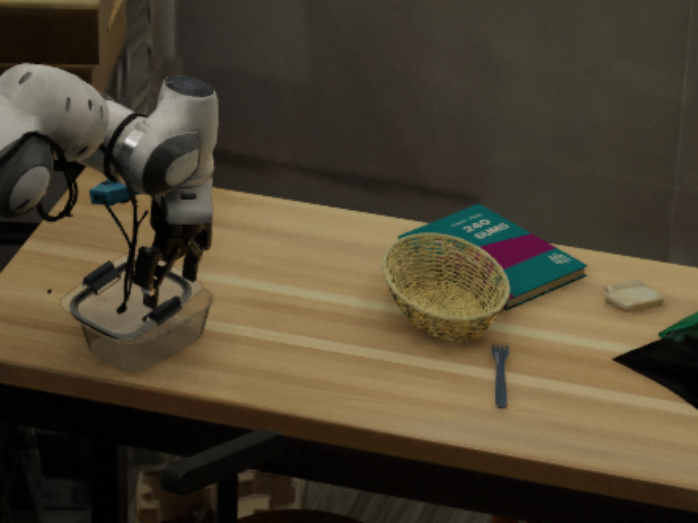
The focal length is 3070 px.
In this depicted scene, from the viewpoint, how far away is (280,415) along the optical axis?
4263mm

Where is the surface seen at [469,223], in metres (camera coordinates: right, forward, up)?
(0.184, 4.699, 0.058)

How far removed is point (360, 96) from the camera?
5612 millimetres

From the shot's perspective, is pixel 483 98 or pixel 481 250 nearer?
pixel 481 250

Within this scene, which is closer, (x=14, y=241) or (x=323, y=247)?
(x=323, y=247)

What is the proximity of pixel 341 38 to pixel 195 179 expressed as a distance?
1415 mm

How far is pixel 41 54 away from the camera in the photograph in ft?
17.237

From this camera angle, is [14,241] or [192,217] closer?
[192,217]

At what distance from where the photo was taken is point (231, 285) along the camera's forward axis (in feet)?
14.963

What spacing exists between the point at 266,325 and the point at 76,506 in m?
1.360

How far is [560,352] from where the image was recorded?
4.417 meters

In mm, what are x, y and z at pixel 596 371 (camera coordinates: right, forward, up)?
(353, 4375, -157)

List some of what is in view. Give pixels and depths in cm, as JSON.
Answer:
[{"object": "woven basket", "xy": [437, 316], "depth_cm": 438.5}]

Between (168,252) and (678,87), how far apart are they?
1348mm

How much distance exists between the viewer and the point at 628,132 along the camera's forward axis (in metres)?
5.394

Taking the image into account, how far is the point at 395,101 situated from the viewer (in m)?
5.583

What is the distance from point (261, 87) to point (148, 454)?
752 mm

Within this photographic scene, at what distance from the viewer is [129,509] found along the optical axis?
572.4 centimetres
